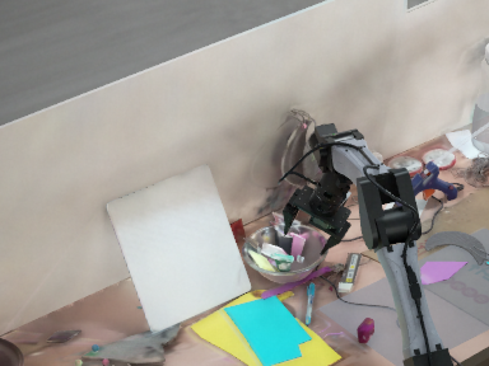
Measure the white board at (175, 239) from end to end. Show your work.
Physical size ≈ 25.8 cm
Edges: (155, 183), (202, 311)
Apparent size = √((202 - 155)² + (311 - 183)²) = 136 px
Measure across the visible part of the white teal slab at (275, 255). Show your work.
Physical size ≈ 6.4 cm
Edges: (262, 247), (290, 265)
Apparent size = √((290 - 262)² + (265 - 247)²) = 33 px
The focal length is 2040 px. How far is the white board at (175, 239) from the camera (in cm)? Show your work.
Distance from the camera = focal length · physical size / apparent size = 2040 · 25.8 / 136 = 387.0 cm
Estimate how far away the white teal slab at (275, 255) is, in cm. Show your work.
Distance from the camera = focal length · physical size / apparent size = 2040 · 6.4 / 33 = 395.6 cm
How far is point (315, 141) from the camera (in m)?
3.81
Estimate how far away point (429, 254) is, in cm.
400.0
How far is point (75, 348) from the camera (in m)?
3.78
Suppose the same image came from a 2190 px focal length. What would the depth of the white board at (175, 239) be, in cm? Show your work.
Distance from the camera = focal length · physical size / apparent size = 2190 · 25.8 / 136 = 415.5 cm
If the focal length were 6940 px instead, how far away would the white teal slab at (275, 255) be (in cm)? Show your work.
Distance from the camera = focal length · physical size / apparent size = 6940 · 6.4 / 33 = 1345.9 cm
